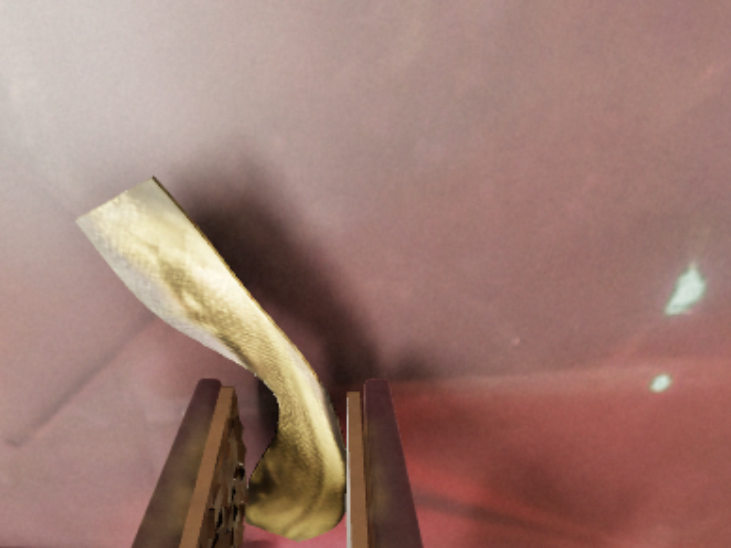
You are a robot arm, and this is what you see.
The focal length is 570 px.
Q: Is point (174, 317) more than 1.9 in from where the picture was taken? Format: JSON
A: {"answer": true}
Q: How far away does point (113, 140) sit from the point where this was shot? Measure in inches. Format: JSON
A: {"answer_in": 3.3}
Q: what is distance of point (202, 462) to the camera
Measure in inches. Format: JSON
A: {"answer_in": 3.0}
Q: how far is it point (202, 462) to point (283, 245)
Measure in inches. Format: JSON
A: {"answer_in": 1.4}
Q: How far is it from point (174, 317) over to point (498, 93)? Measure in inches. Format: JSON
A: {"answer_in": 2.2}
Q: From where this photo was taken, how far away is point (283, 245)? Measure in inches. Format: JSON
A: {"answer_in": 3.7}
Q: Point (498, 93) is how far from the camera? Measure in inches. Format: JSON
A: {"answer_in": 3.3}
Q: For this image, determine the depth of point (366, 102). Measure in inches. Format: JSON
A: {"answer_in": 3.3}
